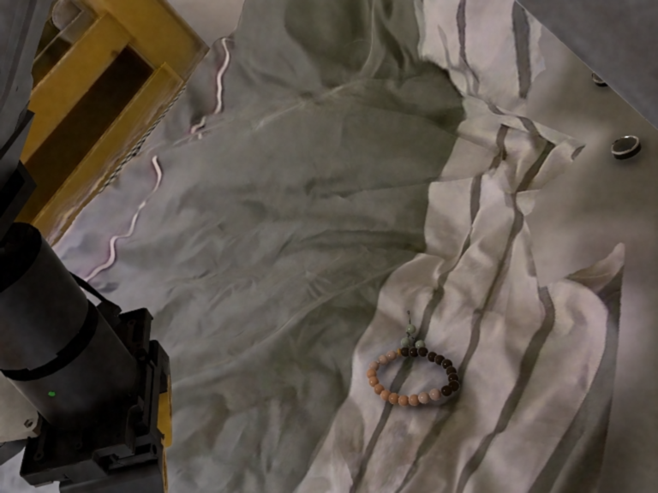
camera proximity point [131, 156] vs point [167, 12] - Point [131, 156]
camera proximity the black silver ring at [619, 141] vs point [181, 50] - The black silver ring at [619, 141]
camera proximity point [33, 42] vs point [17, 143] - Point [33, 42]
point [52, 365] camera range - 369mm
point [104, 338] observed depth - 387mm
3D dist point [17, 143] to the black silver ring at [619, 141] - 437mm
